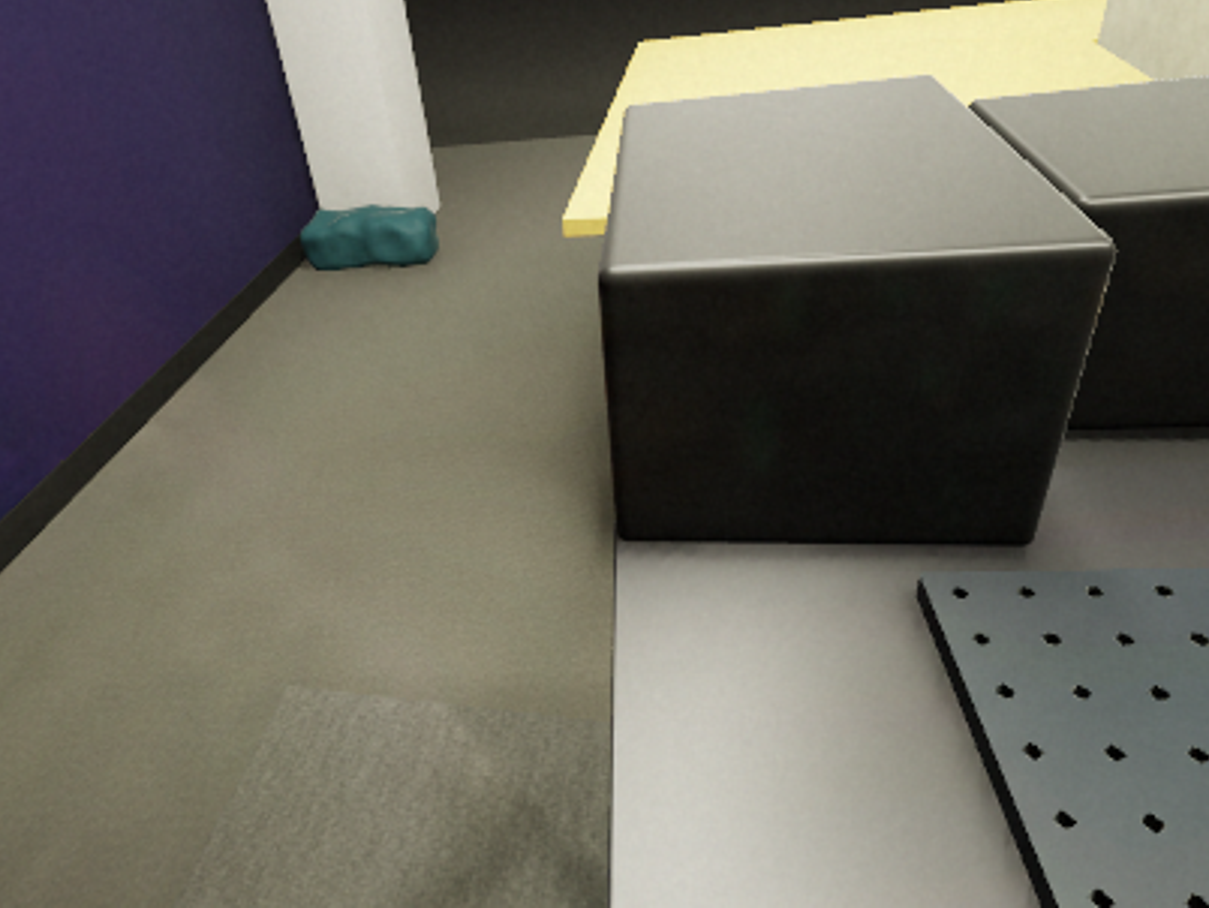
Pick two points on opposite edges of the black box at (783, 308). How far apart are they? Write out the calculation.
Physical span: about 18.8 cm
Edges: (598, 306), (1097, 313)
Span in pixels = sqrt((1097 - 598)^2 + (313 - 306)^2) = 499 px
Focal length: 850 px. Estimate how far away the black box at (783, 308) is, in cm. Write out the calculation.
Distance = focal length * physical span / span in pixels = 850 * 18.8 / 499 = 32.0 cm
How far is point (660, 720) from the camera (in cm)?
34.3
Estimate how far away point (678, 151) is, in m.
0.464
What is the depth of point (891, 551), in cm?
40.1
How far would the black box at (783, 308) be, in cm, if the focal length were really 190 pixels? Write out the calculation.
Distance = focal length * physical span / span in pixels = 190 * 18.8 / 499 = 7.2 cm
